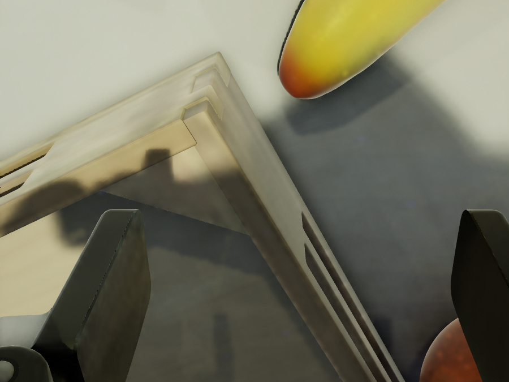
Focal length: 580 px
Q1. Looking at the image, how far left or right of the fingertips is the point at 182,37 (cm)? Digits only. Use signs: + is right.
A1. -3.9

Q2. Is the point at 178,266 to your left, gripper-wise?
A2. yes

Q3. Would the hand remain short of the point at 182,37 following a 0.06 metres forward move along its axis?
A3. yes

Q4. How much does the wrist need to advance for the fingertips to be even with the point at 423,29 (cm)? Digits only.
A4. 10.1

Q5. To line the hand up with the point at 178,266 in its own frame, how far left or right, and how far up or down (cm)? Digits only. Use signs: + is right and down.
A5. [-4.8, 8.1]

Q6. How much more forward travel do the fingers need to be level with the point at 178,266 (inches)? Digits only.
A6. 3.7

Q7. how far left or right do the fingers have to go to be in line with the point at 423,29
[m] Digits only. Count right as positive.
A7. 0.044

